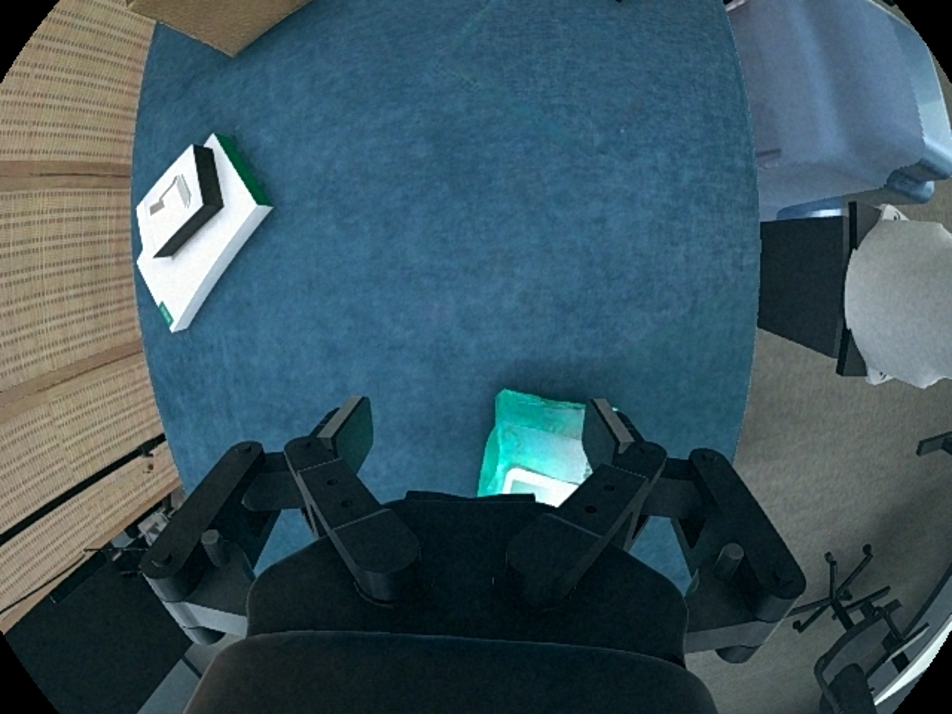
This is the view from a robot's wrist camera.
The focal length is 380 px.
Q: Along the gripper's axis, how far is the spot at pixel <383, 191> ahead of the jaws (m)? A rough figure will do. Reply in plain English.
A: In the gripper's forward direction, the gap from the tips to the spot at pixel <383, 191> measures 0.17 meters.
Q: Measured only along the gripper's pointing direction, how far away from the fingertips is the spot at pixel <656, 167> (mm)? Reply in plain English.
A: Along where the gripper points, the separation between its tips and the spot at pixel <656, 167> is 143 millimeters.
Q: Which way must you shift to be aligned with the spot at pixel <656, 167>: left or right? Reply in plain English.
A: With the gripper as reference, the spot at pixel <656, 167> sits to the right.
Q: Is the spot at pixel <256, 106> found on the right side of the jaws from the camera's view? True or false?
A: false
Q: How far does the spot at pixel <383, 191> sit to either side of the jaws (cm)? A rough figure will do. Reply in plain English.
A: The arm's lateral step to align the jaws with the spot at pixel <383, 191> is 8 centimeters left.
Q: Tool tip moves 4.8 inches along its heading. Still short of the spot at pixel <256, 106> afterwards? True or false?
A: true
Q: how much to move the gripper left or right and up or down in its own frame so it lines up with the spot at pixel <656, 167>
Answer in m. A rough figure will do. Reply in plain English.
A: The sideways and vertical offset from the gripper's axis to the spot at pixel <656, 167> is 0.14 meters right and 0.14 meters up.
